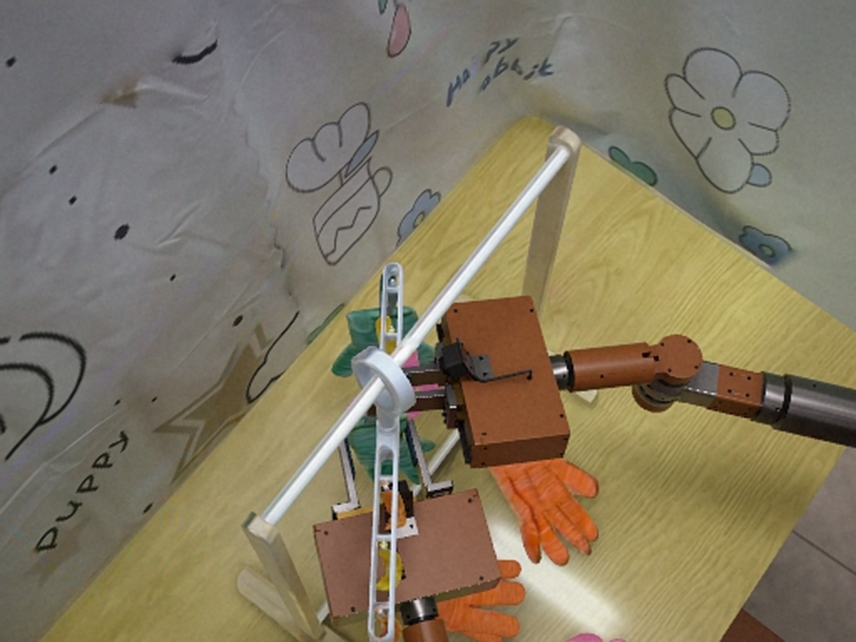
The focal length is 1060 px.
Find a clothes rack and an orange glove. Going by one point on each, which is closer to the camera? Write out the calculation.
Clothes rack: pixel (549, 196), depth ≈ 101.1 cm
Orange glove: pixel (530, 509), depth ≈ 125.1 cm
Compare the depths: 101.1 < 125.1
Closer to the camera: clothes rack
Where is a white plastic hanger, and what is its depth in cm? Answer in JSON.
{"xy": [397, 405], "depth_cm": 84.0}
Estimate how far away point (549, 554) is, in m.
1.235
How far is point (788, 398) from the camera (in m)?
1.036
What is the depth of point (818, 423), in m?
1.024
